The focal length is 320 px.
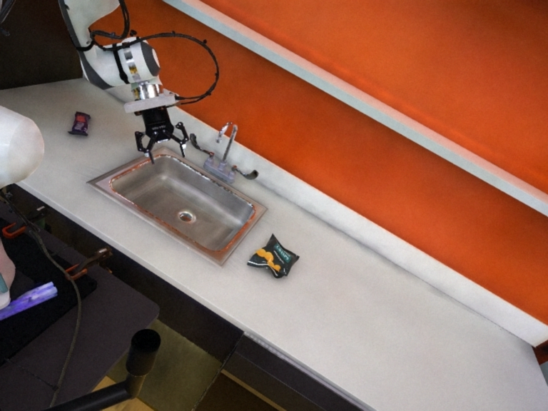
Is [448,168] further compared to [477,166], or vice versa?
[448,168]

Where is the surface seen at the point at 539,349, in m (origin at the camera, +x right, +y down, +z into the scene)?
(1.026, 0.558, 1.233)

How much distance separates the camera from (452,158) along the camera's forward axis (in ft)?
2.829

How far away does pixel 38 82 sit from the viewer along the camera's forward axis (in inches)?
48.05

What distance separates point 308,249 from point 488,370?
0.689 meters

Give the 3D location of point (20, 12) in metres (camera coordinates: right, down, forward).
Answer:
(-0.824, -0.627, 1.037)

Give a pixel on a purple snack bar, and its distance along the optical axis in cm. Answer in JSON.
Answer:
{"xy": [80, 118], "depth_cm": 114.9}

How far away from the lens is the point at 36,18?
1.089 m

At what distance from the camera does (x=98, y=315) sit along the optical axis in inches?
27.46

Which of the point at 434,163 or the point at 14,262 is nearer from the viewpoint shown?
the point at 14,262

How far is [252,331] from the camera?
2.649 feet

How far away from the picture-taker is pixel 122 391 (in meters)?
0.302

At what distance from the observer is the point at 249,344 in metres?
0.792

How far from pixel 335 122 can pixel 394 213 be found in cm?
40.5

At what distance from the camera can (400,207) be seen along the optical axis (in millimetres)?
1168

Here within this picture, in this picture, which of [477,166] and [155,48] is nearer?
[477,166]

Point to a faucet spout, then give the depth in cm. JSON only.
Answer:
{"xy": [219, 140], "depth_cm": 108.2}

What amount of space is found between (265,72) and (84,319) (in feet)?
2.989

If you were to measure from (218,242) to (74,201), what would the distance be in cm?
45.7
